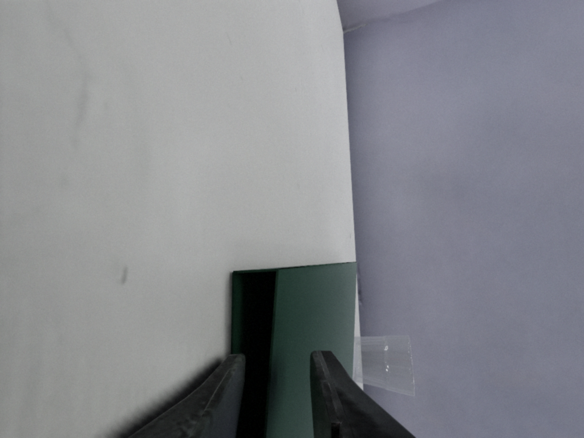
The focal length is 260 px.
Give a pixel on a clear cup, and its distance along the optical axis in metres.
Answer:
(394, 364), 0.384 metres

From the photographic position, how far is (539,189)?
0.53 meters

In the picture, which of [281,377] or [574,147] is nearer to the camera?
[281,377]

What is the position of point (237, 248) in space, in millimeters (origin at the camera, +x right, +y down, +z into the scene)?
(-27, 15, 129)

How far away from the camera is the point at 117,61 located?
75mm

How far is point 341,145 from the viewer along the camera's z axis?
0.50 meters

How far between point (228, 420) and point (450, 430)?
2.192ft

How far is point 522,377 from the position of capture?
50.1 centimetres

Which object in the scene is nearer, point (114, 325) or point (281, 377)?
point (114, 325)

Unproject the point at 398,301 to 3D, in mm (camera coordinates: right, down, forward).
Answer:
(242, 186, 589)

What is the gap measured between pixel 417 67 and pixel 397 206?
13.88 inches

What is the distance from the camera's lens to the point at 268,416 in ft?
0.35

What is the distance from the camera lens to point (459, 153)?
588 mm

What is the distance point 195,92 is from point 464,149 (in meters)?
0.65

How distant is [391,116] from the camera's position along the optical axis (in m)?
0.65

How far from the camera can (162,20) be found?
93 millimetres

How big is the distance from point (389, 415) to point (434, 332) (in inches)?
23.54
